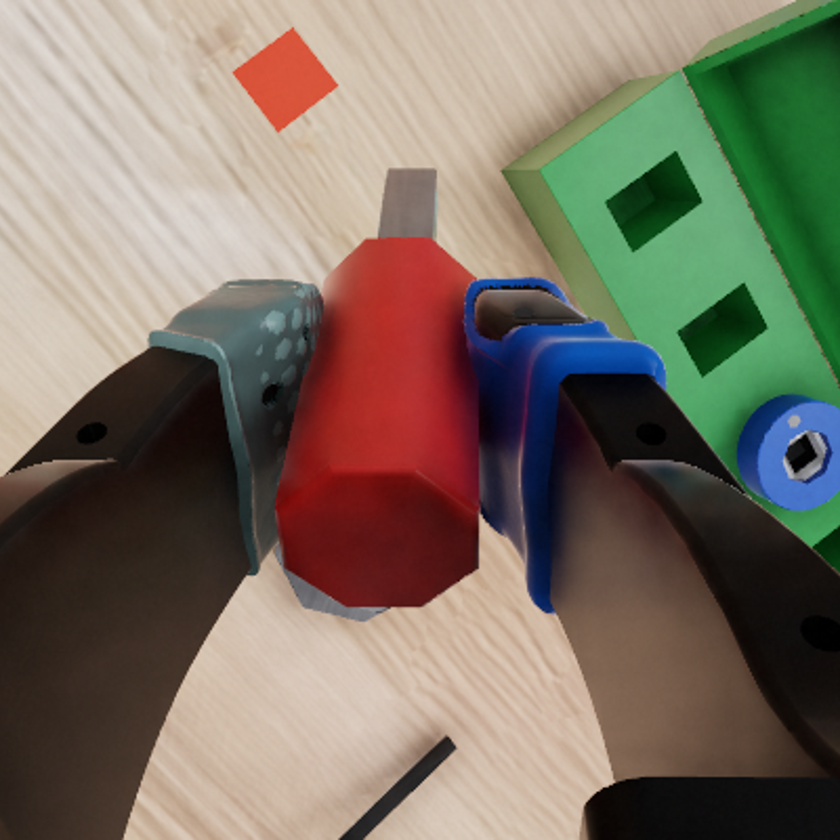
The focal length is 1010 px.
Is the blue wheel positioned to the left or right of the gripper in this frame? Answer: I'm going with right.
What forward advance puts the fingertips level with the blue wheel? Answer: About 12 centimetres, forward only.
